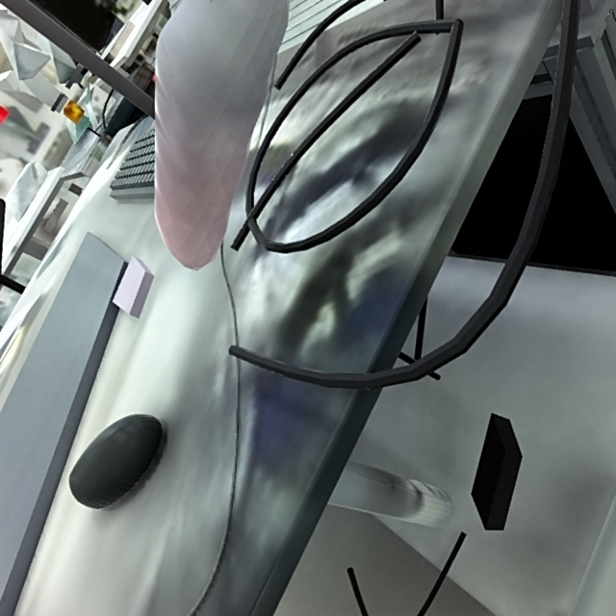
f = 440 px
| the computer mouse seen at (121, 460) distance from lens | 313 mm |
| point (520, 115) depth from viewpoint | 1006 mm |
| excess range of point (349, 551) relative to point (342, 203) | 796 mm |
